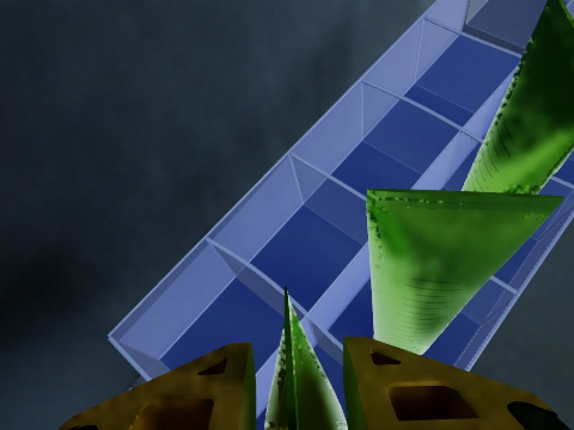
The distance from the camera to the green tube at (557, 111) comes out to 13.7 centimetres.
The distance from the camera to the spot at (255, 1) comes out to 16.0 centimetres.
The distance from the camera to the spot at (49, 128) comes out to 12.5 centimetres.
